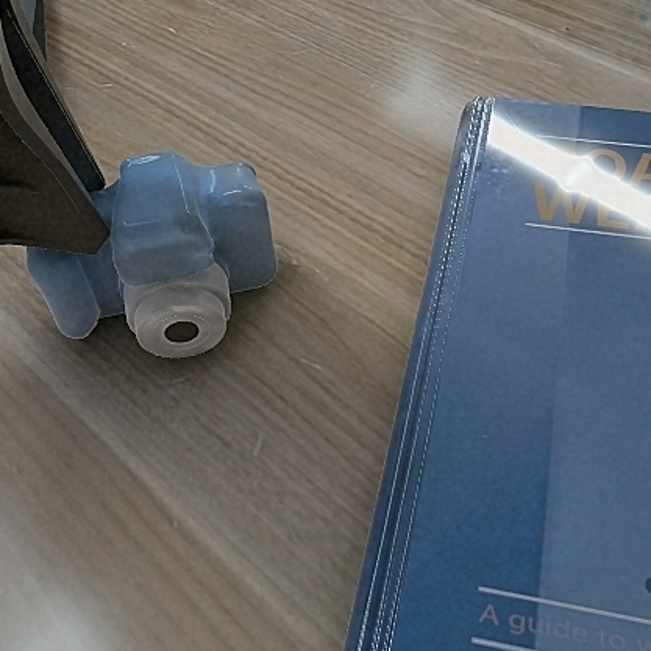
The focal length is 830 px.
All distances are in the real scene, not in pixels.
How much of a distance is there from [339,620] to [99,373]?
12.3 cm

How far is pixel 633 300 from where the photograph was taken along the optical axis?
273 millimetres

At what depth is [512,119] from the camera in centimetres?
33.5

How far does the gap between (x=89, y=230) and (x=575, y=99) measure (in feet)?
0.76

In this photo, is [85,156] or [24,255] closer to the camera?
[85,156]

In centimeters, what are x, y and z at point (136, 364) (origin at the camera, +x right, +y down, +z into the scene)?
(-6.8, 1.4, 30.0)

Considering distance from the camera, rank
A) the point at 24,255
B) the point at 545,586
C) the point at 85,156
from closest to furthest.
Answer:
the point at 545,586, the point at 85,156, the point at 24,255

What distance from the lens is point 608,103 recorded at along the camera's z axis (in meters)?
0.37

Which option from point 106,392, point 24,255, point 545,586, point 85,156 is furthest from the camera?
point 24,255

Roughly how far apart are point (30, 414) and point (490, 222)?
176 millimetres

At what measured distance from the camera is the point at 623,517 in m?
0.23

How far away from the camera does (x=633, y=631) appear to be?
208 millimetres

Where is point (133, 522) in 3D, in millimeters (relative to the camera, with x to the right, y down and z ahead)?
(-60, 61, 262)

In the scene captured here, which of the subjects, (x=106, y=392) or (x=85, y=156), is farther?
(x=106, y=392)

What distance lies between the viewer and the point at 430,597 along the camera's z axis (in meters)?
0.22

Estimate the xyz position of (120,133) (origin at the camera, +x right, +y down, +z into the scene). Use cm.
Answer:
(-9.4, -8.8, 38.3)

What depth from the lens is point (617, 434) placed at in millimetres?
242

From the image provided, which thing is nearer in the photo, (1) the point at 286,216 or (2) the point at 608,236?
(2) the point at 608,236

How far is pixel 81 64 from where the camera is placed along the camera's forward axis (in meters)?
0.42

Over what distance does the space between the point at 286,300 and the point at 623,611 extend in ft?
0.52

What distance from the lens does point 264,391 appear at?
289 millimetres

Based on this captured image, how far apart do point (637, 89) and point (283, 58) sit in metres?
0.17

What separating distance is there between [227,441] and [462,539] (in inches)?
3.50
